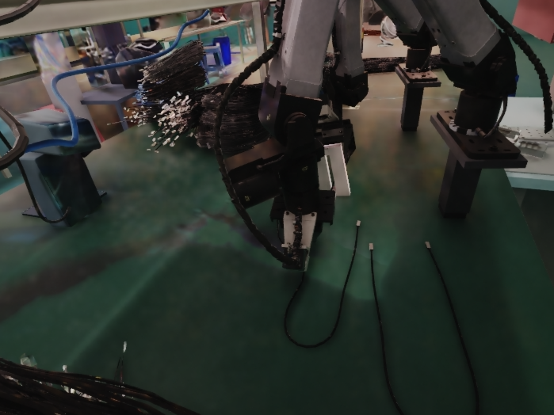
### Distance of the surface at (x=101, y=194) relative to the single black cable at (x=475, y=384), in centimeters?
82.7 centimetres

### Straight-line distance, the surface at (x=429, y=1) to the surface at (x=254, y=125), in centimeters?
59.5 centimetres

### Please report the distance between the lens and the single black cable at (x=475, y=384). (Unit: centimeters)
37.4 centimetres

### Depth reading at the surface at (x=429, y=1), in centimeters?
40.0 centimetres

